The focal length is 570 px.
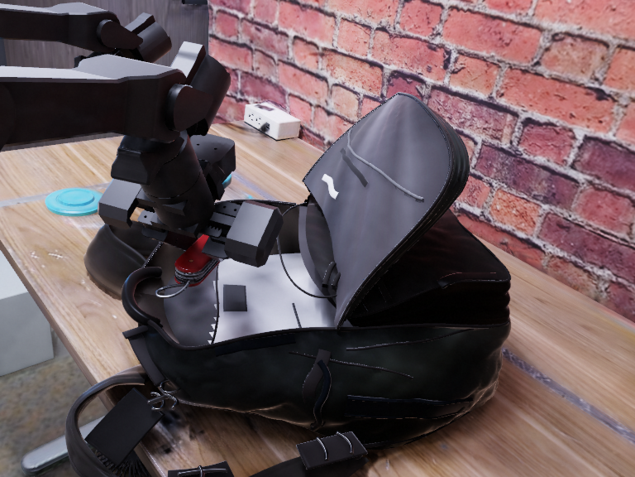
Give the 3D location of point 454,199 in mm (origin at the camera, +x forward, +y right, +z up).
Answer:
(558, 133, 38)

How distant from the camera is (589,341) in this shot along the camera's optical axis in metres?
0.86

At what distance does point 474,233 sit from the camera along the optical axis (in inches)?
43.78

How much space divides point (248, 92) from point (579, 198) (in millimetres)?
921

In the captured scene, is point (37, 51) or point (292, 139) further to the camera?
point (37, 51)

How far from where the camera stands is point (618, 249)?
0.93 m

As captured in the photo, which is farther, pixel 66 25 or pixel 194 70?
pixel 66 25

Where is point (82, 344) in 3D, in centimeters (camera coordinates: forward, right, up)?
(70.6, -29.0, -13.1)

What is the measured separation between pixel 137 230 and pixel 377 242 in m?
0.44

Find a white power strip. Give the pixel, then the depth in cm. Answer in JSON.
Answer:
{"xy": [255, 115], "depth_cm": 142.5}

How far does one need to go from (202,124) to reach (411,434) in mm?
395

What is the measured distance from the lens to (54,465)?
1.50 meters

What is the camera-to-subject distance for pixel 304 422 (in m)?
0.61

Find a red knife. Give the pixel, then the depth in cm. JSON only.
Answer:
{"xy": [194, 265], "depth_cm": 60.8}

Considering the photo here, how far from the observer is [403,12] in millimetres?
1083

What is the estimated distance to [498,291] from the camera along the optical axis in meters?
0.63

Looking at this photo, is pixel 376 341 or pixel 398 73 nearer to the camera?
pixel 376 341

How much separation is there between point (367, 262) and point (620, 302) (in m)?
0.57

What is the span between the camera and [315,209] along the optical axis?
2.600ft

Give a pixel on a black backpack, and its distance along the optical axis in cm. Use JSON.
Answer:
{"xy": [418, 349], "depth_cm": 61.6}
